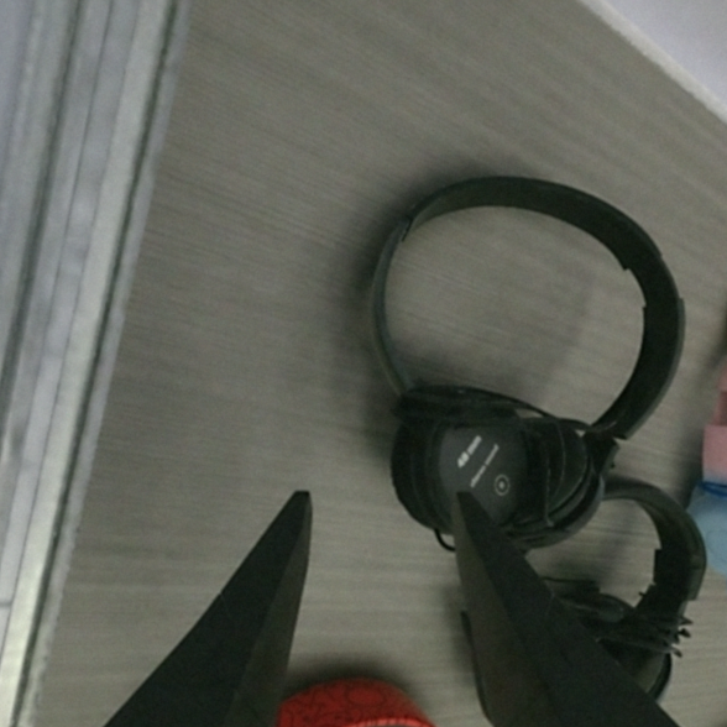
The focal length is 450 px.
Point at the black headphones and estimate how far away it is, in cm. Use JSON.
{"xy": [482, 451], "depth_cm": 20.6}
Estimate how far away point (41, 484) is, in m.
0.198
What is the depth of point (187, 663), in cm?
7.3
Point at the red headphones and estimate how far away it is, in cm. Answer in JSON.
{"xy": [348, 709], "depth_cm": 24.2}
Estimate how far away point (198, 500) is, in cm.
21.6
